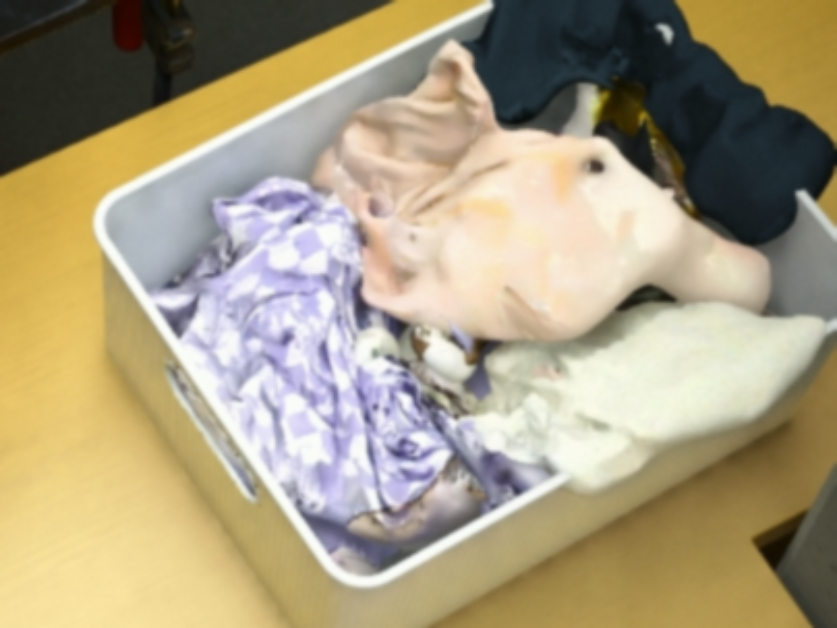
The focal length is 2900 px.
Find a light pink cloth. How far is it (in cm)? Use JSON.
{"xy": [527, 200], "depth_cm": 169.9}
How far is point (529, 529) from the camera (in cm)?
170.0
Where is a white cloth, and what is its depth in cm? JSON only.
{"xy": [643, 365], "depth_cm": 167.5}
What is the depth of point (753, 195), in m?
1.74
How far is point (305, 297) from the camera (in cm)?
170.7
